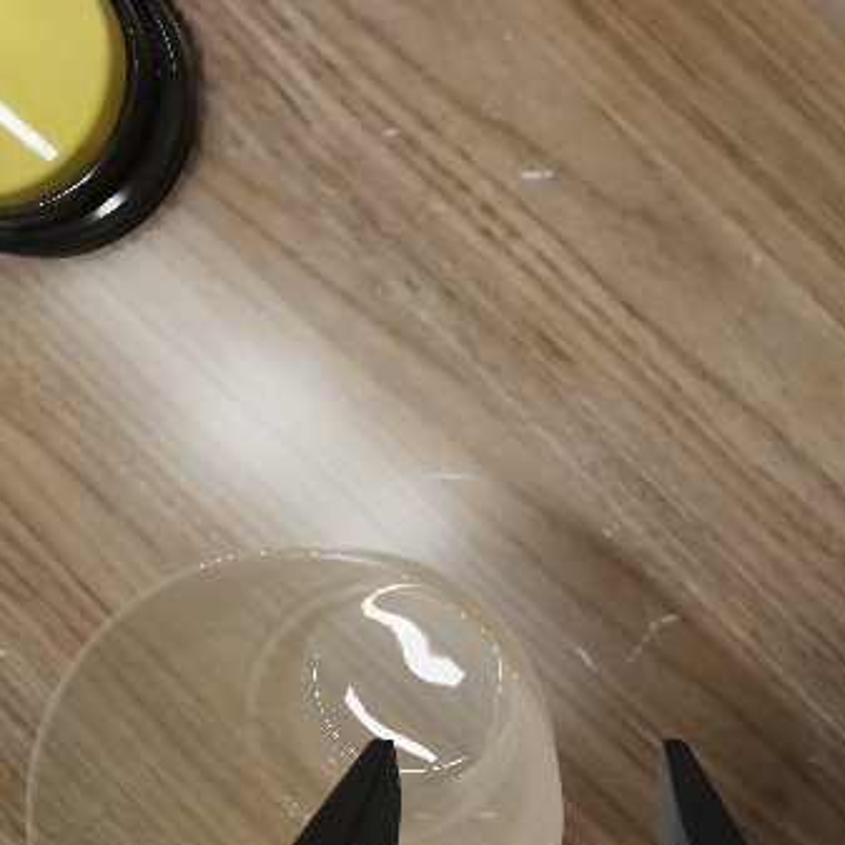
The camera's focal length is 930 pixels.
Relative to the gripper, the spot at pixel (833, 730) is on the right.
I need to move sideways to line up with the spot at pixel (357, 23), and the move is 5.3cm left.
The image puts the spot at pixel (430, 339) at a depth of 26.5cm.
The fingertips would draw even with the spot at pixel (357, 23) after a forward move of 20.1cm.
Along the gripper's pointing direction, the spot at pixel (833, 730) lies ahead of the fingertips by 9.1cm.
